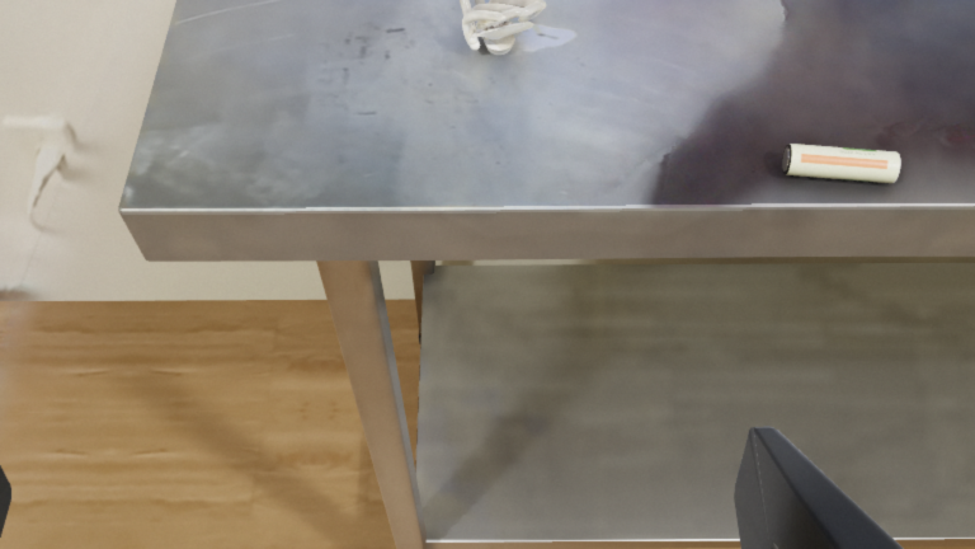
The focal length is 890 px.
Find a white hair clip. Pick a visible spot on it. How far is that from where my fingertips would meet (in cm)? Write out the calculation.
Where the fingertips would meet: at (369, 457), depth ≈ 11.9 cm
White hair clip: at (489, 15), depth ≈ 41.6 cm
Forward = object depth - fingertip depth = 41.6 - 11.9 = 29.7 cm
Right of the fingertips ≈ 1.7 cm
Down from the fingertips ≈ -14.5 cm
Distance = sqrt(forward^2 + right^2 + down^2) = sqrt(29.7^2 + 1.7^2 + (-14.5)^2) = 33.1 cm
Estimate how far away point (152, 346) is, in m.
1.400
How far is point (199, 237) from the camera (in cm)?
41.3
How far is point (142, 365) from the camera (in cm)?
138.1
